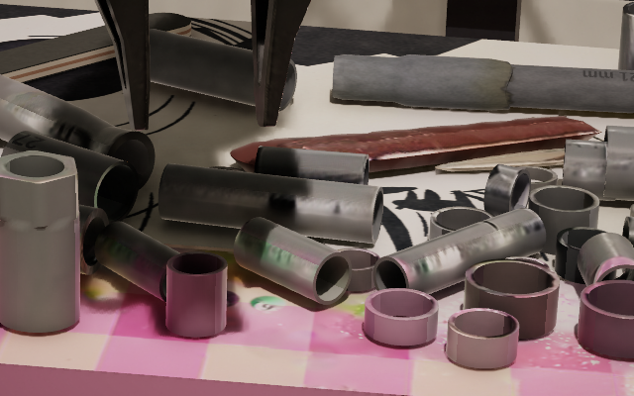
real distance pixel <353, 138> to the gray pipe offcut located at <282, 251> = 14.2 centimeters
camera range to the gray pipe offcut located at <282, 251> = 77.5 centimeters
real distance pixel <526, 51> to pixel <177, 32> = 18.8 centimeters
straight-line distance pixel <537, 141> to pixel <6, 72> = 26.7 centimeters
